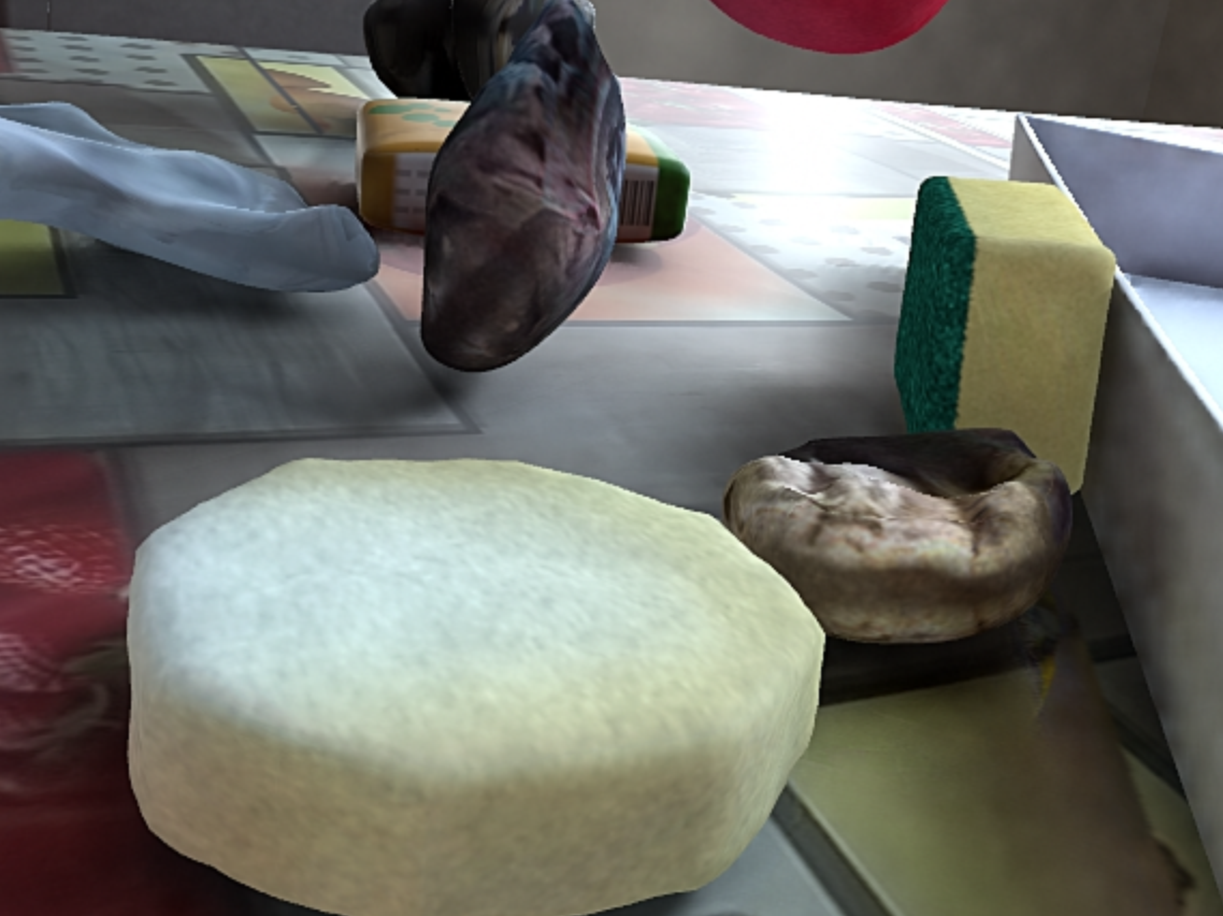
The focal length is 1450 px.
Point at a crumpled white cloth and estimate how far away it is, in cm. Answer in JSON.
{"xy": [239, 229], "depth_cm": 26.1}
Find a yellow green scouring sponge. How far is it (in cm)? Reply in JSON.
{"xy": [959, 340], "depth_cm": 23.2}
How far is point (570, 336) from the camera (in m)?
0.286
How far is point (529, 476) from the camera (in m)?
0.178
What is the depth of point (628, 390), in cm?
26.5
